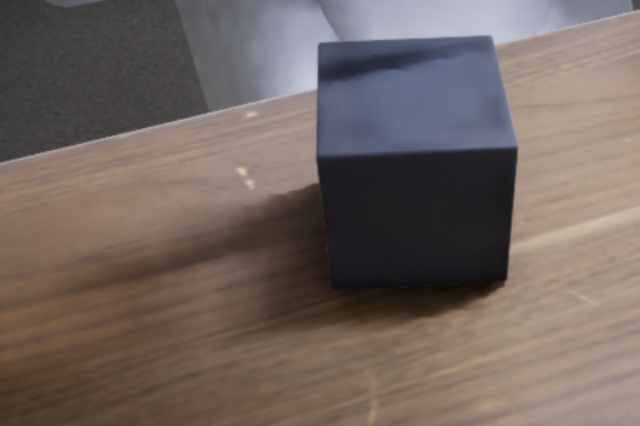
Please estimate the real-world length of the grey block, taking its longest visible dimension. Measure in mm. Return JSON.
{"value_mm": 73}
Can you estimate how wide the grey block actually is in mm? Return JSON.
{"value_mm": 52}
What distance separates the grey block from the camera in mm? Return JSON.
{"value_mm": 241}
